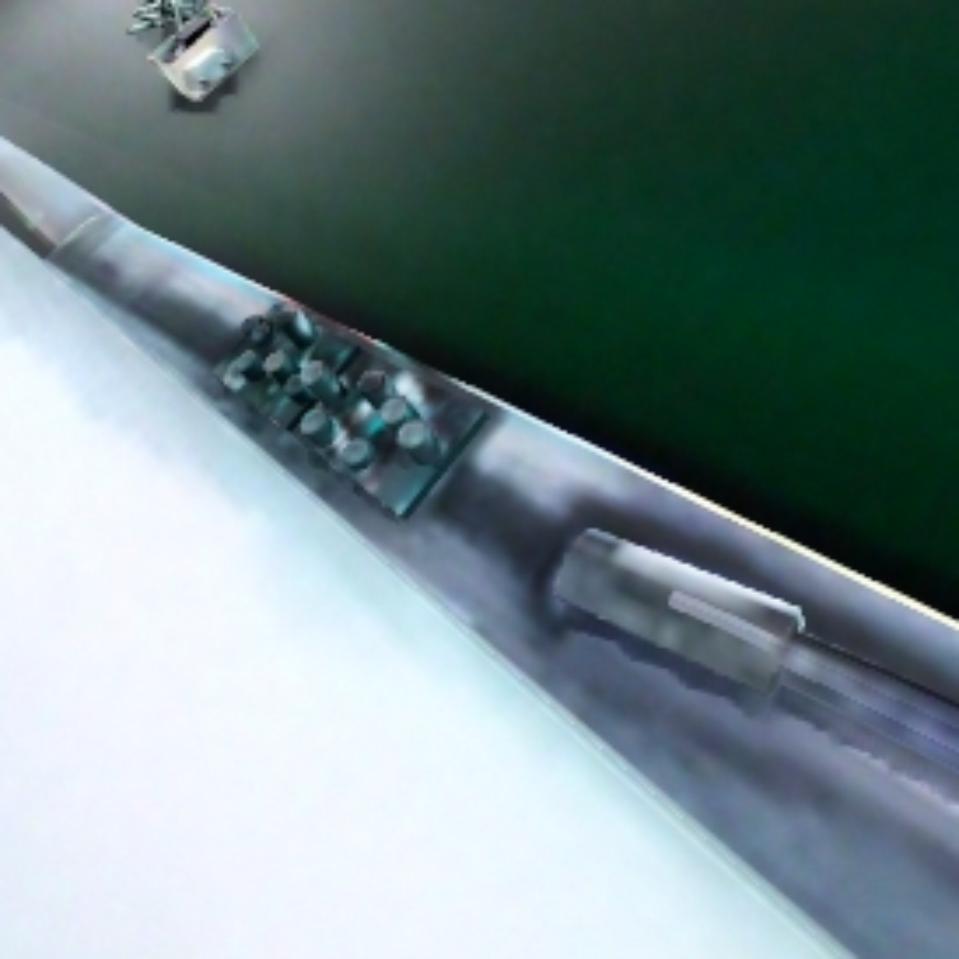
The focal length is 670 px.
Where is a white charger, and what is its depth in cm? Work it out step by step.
Location: (211, 61)
Edges: (168, 82), (242, 21)
Span in the image = sqrt((242 - 168)^2 + (82 - 21)^2) = 96 px
Physical span ≈ 6.5 cm
Distance from the camera = focal length * physical span / span in the image = 670 * 6.5 / 96 = 45.4 cm
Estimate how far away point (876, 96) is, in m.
0.188
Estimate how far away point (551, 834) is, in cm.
6.1
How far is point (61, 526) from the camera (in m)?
0.121
